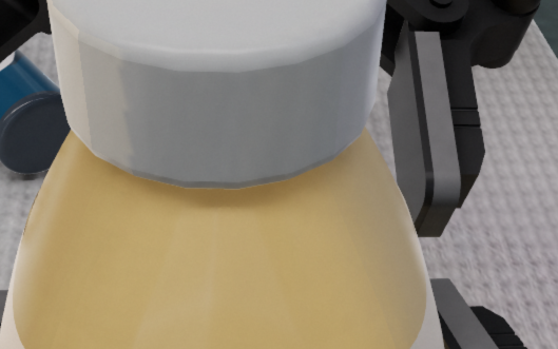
Comparing how far the spot at (468, 155) and the spot at (268, 194) are from the camera, the farther is the spot at (468, 155).
In this image, the depth of the spot at (142, 179) is roughly 9.7cm.
Comparing the spot at (517, 267) with the spot at (89, 299), the nearer to the camera is the spot at (89, 299).
The spot at (89, 299) and the spot at (268, 194) are 2.3cm apart.
Straight-line distance, the spot at (194, 248) to the spot at (142, 179): 0.9cm.
The spot at (363, 231) appears at a camera distance of 10.4cm.
